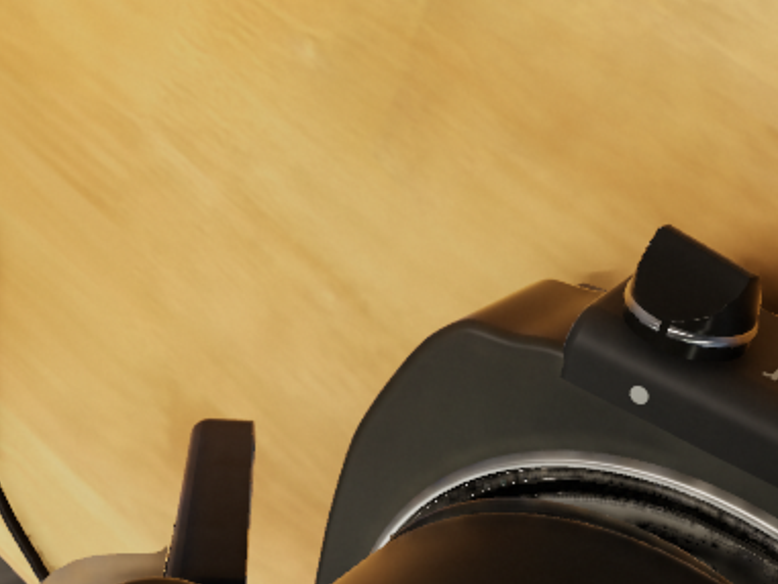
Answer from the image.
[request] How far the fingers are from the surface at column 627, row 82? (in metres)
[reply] 0.197
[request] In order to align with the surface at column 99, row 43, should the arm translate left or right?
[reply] left
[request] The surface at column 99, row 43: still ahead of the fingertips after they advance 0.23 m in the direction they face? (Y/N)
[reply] Y
